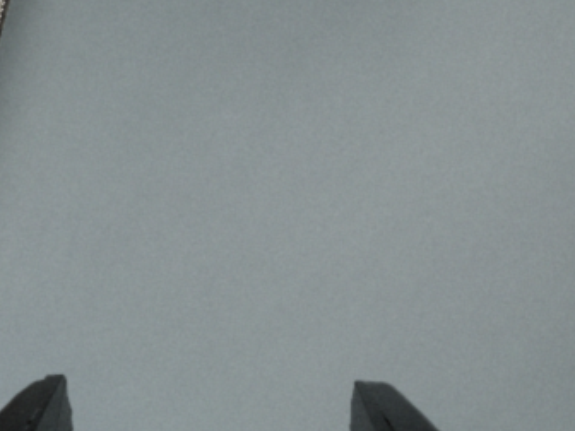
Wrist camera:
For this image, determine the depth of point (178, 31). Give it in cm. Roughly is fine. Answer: I'd say 24cm.
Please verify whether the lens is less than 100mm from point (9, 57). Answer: no
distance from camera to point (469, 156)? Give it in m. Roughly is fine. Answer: Estimated at 0.26m.
